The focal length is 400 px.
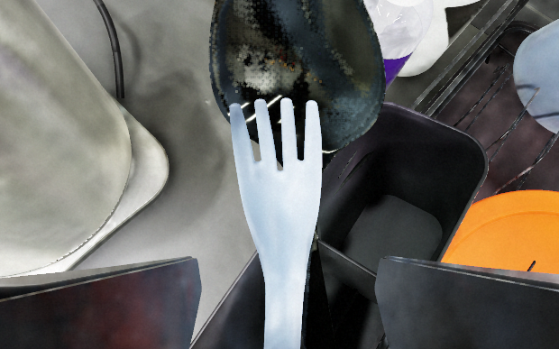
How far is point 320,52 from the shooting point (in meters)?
0.129

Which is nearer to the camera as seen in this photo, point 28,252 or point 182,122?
point 28,252

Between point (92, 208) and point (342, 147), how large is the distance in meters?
0.177

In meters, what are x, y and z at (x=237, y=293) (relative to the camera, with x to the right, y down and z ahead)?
(-0.015, 0.044, 0.147)

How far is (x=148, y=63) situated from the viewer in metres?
0.340

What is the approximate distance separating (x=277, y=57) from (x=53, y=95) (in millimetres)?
111

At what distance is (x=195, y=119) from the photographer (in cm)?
32.8

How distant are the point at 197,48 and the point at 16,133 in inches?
8.34

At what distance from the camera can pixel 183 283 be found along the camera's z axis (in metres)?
0.085

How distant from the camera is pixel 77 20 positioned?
346 mm

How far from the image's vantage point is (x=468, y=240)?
0.803ft

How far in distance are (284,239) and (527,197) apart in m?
0.178

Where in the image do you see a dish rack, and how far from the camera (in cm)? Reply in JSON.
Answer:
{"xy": [487, 53], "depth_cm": 32.3}

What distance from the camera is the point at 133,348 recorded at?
0.060m

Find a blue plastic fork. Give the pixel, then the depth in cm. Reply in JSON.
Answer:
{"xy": [278, 220], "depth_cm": 14.5}

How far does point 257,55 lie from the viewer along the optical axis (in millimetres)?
132

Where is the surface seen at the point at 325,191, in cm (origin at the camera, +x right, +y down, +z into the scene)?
(2.0, 0.7, 17.5)

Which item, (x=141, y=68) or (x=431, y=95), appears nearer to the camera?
(x=141, y=68)

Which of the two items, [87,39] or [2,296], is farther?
[87,39]
